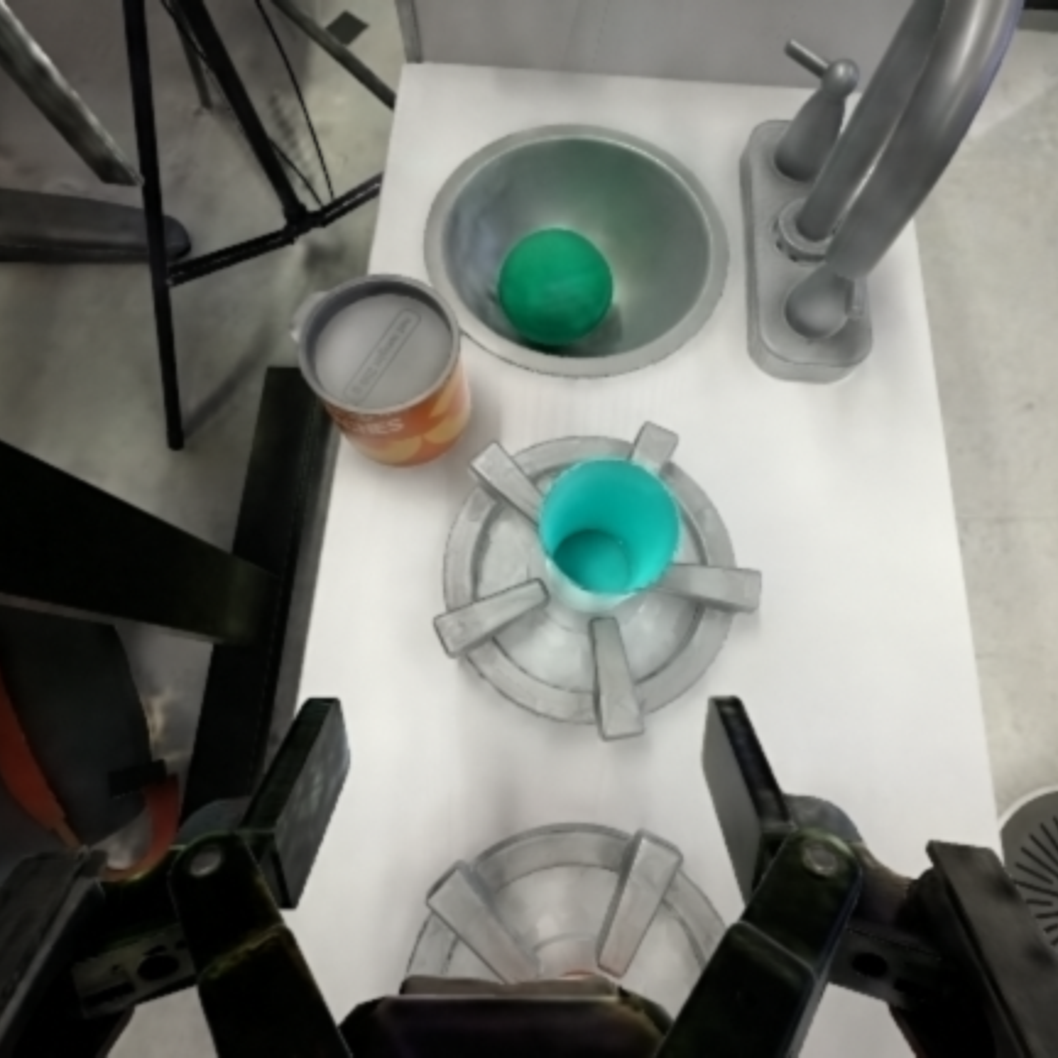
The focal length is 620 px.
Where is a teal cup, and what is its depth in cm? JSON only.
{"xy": [630, 535], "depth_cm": 26.0}
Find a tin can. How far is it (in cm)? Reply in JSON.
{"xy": [410, 434], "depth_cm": 26.4}
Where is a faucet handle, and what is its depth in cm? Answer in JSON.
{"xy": [819, 312], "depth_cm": 29.0}
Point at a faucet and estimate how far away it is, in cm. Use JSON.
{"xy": [941, 45], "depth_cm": 17.4}
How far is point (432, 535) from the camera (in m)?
0.287
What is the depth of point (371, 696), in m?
0.266
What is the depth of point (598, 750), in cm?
26.2
